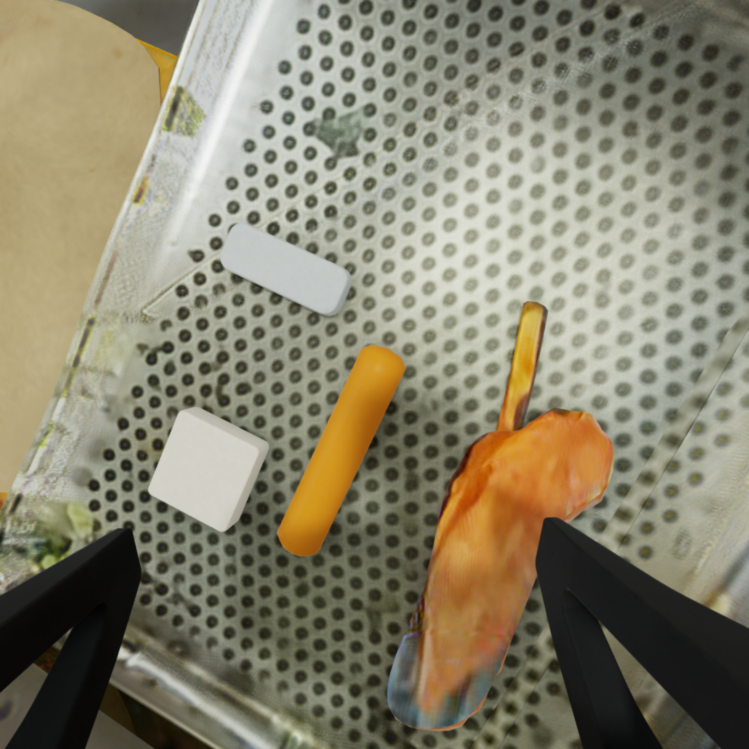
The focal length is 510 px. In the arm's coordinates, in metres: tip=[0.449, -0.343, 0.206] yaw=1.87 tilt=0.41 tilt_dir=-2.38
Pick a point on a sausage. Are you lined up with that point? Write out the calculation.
Sausage: pixel (346, 422)
Spot straight below the gripper: (399, 440)
Offset right in the image ≈ -0.020 m
Offset up in the image ≈ 0.011 m
Image right, in the arm's axes = (cos(yaw), sin(yaw)) = (cos(1.87), sin(1.87)) = (-0.295, 0.956)
Image up, in the arm's axes = (-sin(yaw), cos(yaw)) = (-0.956, -0.295)
Move = offset right * image right + offset up * image up = -0.020 * (-0.295, 0.956) + 0.011 * (-0.956, -0.295) = (-0.005, -0.022) m
Goal = tip + move = (0.449, -0.343) + (-0.005, -0.022) = (0.444, -0.365) m
Length of the move = sqrt((-0.005)^2 + (-0.022)^2) = 0.023 m
Lined up (within 0.02 m)? 0.023 >= 0.02, so no
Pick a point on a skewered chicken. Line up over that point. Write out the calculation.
Skewered chicken: pixel (487, 509)
Spot straight below the gripper: (399, 440)
Offset right in the image ≈ 0.037 m
Offset up in the image ≈ -0.021 m
Image right, in the arm's axes = (cos(yaw), sin(yaw)) = (cos(1.87), sin(1.87)) = (-0.295, 0.956)
Image up, in the arm's axes = (-sin(yaw), cos(yaw)) = (-0.956, -0.295)
Move = offset right * image right + offset up * image up = 0.037 * (-0.295, 0.956) + (-0.021) * (-0.956, -0.295) = (0.009, 0.042) m
Goal = tip + move = (0.449, -0.343) + (0.009, 0.042) = (0.458, -0.301) m
Length of the move = sqrt(0.009^2 + 0.042^2) = 0.043 m
Lined up before moving (within 0.02 m)? 0.043 >= 0.02, so no
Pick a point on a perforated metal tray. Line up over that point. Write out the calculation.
Perforated metal tray: pixel (614, 539)
Spot straight below the gripper: (399, 440)
Offset right in the image ≈ 0.090 m
Offset up in the image ≈ -0.036 m
Image right, in the arm's axes = (cos(yaw), sin(yaw)) = (cos(1.87), sin(1.87)) = (-0.295, 0.956)
Image up, in the arm's axes = (-sin(yaw), cos(yaw)) = (-0.956, -0.295)
Move = offset right * image right + offset up * image up = 0.090 * (-0.295, 0.956) + (-0.036) * (-0.956, -0.295) = (0.008, 0.097) m
Goal = tip + move = (0.449, -0.343) + (0.008, 0.097) = (0.457, -0.246) m
Length of the move = sqrt(0.008^2 + 0.097^2) = 0.097 m
Lined up before moving (within 0.02 m)? 0.097 >= 0.02, so no
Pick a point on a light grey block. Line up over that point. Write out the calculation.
Light grey block: pixel (291, 262)
Spot straight below the gripper: (399, 440)
Offset right in the image ≈ -0.046 m
Offset up in the image ≈ 0.077 m
Image right, in the arm's axes = (cos(yaw), sin(yaw)) = (cos(1.87), sin(1.87)) = (-0.295, 0.956)
Image up, in the arm's axes = (-sin(yaw), cos(yaw)) = (-0.956, -0.295)
Move = offset right * image right + offset up * image up = -0.046 * (-0.295, 0.956) + 0.077 * (-0.956, -0.295) = (-0.060, -0.067) m
Goal = tip + move = (0.449, -0.343) + (-0.060, -0.067) = (0.389, -0.410) m
Length of the move = sqrt((-0.060)^2 + (-0.067)^2) = 0.090 m
Lined up before moving (within 0.02 m)? 0.090 >= 0.02, so no
